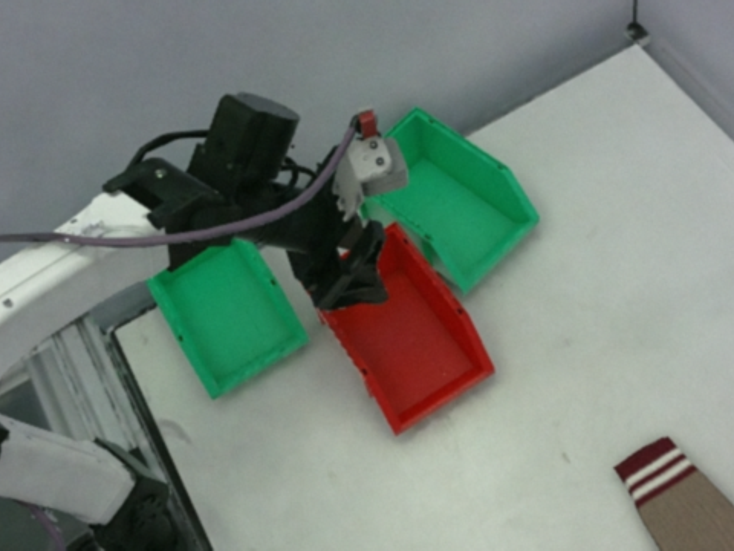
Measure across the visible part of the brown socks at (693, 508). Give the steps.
True size ~ 7.6 cm
Endpoints: (654, 540), (718, 489)
Size in pixels = sqrt((718 - 654)**2 + (540 - 489)**2) = 82 px
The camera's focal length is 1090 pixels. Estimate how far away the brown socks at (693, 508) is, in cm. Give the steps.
Depth = focal length * true size / size in pixels = 1090 * 7.6 / 82 = 101.0 cm
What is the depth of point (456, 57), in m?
1.235
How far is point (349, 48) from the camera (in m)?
1.146
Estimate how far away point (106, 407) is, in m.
1.196
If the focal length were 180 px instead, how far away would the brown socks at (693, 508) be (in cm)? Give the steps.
Depth = focal length * true size / size in pixels = 180 * 7.6 / 82 = 16.7 cm
